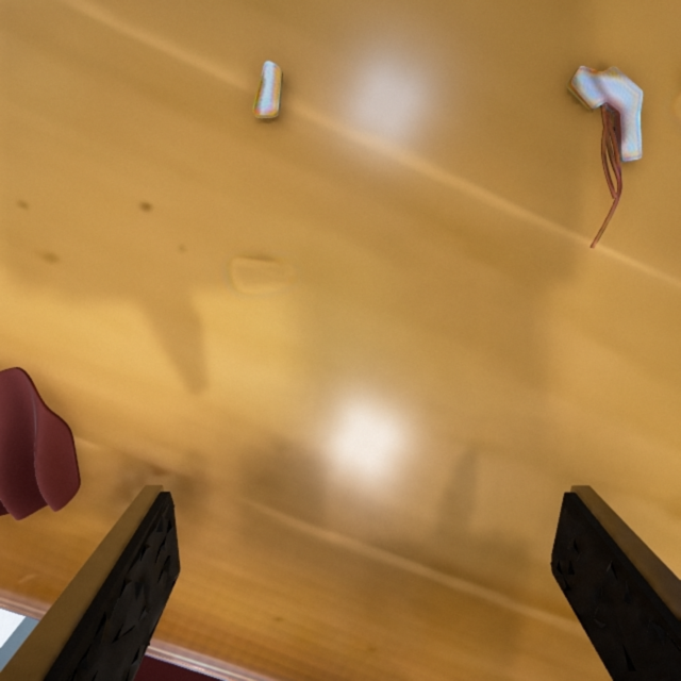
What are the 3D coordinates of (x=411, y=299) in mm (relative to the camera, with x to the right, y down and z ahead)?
(23, -13, 148)

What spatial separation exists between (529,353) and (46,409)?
0.160 metres

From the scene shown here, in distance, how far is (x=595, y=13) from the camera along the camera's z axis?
131mm

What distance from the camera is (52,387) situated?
152 mm

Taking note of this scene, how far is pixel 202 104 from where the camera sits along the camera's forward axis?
13.4 cm

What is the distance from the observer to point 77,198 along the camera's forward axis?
13.9 centimetres

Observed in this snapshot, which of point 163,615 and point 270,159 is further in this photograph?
point 163,615

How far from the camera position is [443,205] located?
14.2cm

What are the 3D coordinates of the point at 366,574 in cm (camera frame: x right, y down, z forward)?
(1.0, 8.8, 17.1)

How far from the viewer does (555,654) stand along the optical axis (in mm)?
181

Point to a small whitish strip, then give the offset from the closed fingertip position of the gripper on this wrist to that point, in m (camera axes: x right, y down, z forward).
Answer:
(268, 80), offset (-0.026, -0.118, 0.026)

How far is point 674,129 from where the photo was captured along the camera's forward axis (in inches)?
5.45

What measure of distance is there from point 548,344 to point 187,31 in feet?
0.481

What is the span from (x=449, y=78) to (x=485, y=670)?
0.713 feet

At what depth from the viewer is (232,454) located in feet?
0.520

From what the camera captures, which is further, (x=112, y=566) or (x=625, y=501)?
(x=625, y=501)

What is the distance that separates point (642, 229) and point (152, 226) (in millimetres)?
155

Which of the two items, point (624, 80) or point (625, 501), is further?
point (625, 501)
